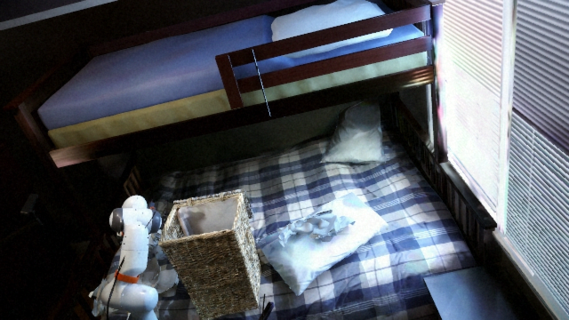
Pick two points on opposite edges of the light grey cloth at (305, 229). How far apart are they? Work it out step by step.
Real size ≈ 40.5 cm
Opposite edges: (279, 235), (354, 220)
Apparent size = √((354 − 279)² + (235 − 220)²) = 76 px
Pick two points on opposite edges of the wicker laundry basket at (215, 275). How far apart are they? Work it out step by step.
Real size ≈ 60.9 cm
Opposite edges: (200, 196), (221, 316)
Apparent size = √((221 − 200)² + (316 − 196)²) = 122 px
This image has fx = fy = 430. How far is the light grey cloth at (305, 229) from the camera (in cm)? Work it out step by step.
Depth = focal length × real size / apparent size = 430 × 40.5 / 76 = 229.1 cm
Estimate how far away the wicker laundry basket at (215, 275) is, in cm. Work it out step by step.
Depth = focal length × real size / apparent size = 430 × 60.9 / 122 = 214.6 cm
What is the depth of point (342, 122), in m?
3.28
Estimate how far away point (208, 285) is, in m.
2.08
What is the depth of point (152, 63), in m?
2.53
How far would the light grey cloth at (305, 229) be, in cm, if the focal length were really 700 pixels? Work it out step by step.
Depth = focal length × real size / apparent size = 700 × 40.5 / 76 = 373.0 cm
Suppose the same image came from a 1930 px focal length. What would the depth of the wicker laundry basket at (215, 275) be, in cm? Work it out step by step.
Depth = focal length × real size / apparent size = 1930 × 60.9 / 122 = 963.4 cm
